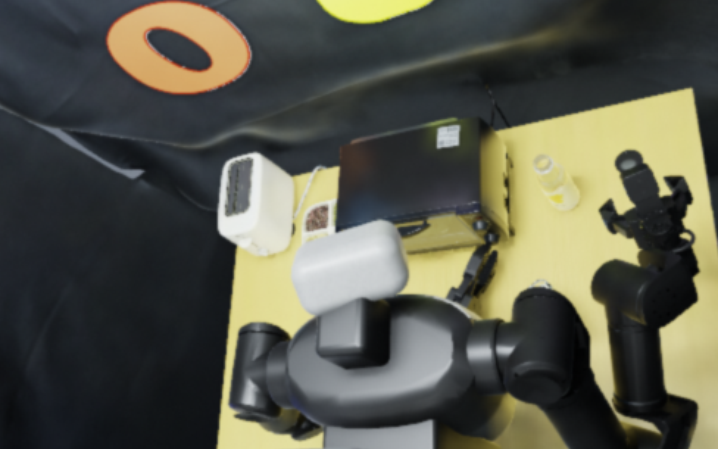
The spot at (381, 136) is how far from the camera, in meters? Approx. 1.88 meters.
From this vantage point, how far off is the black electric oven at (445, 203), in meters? Approx. 1.71 meters.
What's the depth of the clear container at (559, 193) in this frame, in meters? Approx. 1.72 meters.
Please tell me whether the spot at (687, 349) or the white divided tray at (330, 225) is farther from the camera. The white divided tray at (330, 225).
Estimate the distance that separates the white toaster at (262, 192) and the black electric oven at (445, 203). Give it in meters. Approx. 0.54 meters.
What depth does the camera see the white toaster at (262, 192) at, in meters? Approx. 2.04 meters.
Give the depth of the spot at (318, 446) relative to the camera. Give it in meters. Approx. 1.87 meters.
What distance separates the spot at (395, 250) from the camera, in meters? Approx. 1.06 meters.
